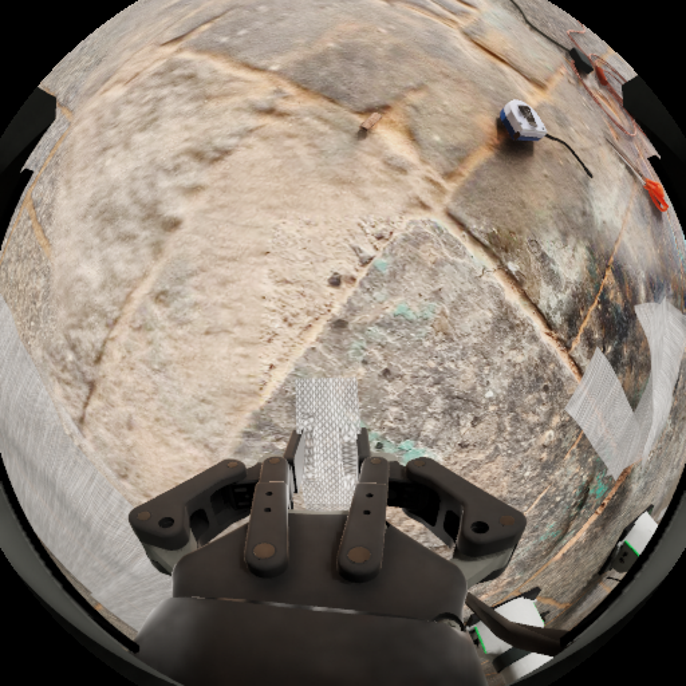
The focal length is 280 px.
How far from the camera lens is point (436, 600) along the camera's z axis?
43mm

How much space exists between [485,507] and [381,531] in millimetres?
37

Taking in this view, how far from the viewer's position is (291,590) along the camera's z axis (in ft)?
0.159

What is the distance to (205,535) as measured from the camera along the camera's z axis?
83mm

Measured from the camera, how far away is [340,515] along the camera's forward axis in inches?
3.18

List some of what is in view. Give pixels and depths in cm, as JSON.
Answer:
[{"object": "gray mesh band", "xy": [608, 402], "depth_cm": 26.2}]

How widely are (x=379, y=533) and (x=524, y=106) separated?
1.373ft

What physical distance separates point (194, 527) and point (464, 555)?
102 millimetres

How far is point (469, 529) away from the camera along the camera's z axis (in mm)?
63

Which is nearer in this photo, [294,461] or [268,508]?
[268,508]

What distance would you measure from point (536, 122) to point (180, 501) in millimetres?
459

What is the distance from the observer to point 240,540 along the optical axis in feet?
0.214

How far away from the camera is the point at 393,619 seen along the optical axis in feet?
0.084

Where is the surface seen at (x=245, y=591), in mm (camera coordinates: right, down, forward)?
(-24, 63, 46)

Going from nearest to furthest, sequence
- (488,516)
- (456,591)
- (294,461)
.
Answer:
(456,591), (488,516), (294,461)

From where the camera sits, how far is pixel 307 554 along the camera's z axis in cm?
6.2

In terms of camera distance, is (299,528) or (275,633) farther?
(299,528)

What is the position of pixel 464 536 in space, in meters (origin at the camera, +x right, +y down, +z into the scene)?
(0.036, 0.057, 0.062)
